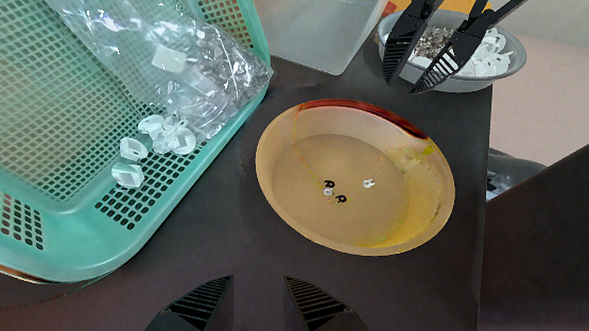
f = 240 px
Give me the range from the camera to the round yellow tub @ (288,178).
302 millimeters
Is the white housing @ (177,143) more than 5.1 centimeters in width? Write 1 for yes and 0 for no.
0
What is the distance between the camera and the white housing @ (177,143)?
322 millimeters
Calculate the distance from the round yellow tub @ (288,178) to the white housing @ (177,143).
157 millimeters
